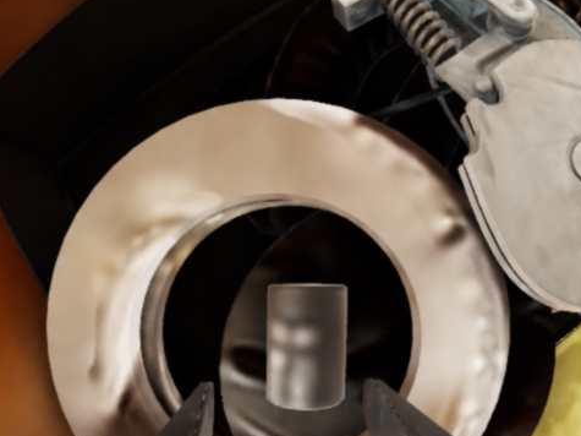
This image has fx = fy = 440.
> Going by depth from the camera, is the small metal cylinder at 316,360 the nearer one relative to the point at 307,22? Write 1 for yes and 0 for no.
1
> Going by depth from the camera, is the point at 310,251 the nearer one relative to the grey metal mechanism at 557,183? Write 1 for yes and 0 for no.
0
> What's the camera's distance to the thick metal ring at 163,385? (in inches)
3.6 inches
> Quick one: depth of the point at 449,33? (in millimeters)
87 millimeters
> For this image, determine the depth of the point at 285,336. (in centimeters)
8.4 centimeters
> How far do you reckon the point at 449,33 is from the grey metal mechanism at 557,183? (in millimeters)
39 millimeters
